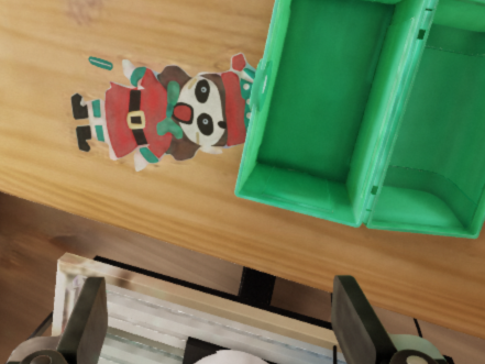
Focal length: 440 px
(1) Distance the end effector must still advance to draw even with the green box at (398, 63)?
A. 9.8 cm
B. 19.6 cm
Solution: A. 9.8 cm
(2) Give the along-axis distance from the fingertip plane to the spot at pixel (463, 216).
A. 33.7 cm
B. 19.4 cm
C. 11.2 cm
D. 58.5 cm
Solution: C. 11.2 cm
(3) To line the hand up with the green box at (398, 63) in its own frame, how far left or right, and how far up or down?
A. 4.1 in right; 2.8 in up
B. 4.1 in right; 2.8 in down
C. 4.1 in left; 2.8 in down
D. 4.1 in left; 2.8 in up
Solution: A. 4.1 in right; 2.8 in up
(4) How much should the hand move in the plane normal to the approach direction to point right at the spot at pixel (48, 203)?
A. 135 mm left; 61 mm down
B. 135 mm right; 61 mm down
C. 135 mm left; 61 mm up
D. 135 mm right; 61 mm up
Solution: A. 135 mm left; 61 mm down
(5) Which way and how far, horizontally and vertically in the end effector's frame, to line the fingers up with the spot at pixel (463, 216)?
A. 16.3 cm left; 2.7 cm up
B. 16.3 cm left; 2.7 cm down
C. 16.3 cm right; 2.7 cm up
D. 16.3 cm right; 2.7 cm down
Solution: D. 16.3 cm right; 2.7 cm down
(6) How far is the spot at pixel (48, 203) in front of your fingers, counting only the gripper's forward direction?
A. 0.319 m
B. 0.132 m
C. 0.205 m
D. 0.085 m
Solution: C. 0.205 m
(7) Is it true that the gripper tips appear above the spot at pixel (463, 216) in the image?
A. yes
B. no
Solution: B. no
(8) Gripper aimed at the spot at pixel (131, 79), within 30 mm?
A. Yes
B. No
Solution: B. No
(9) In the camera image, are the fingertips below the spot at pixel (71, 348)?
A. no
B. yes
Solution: A. no
